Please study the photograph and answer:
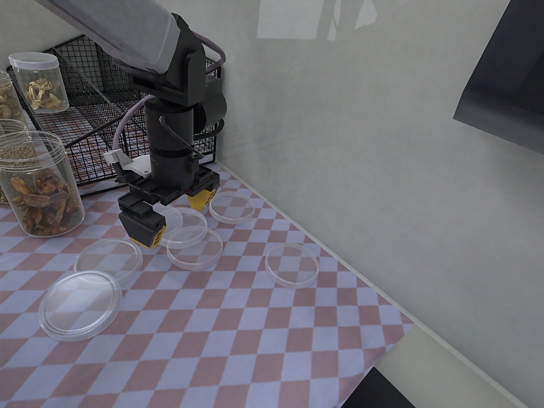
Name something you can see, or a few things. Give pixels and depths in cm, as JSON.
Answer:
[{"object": "black wire rack", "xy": [19, 92], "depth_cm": 59.2}, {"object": "clear plastic lid", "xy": [101, 302], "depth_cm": 34.8}]

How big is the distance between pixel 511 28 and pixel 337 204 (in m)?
0.291

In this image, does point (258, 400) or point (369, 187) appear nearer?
point (258, 400)

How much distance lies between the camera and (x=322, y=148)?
443 millimetres

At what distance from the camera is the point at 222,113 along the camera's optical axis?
430mm

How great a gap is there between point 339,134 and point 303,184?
0.377 ft

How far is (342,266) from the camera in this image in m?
0.482

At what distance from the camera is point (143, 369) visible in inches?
12.46

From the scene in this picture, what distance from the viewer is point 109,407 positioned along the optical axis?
0.936ft

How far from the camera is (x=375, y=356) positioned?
0.365m

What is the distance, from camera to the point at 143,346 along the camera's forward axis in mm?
335

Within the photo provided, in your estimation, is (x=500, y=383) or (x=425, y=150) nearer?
(x=425, y=150)

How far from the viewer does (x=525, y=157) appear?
0.272m

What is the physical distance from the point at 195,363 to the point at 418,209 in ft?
1.061

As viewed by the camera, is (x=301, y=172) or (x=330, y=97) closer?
(x=330, y=97)

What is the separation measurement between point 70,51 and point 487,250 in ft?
3.103

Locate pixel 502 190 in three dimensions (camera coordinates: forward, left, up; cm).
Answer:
(29.4, -23.3, 1.4)

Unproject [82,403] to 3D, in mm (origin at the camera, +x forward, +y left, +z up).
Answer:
(284, 186, -195)
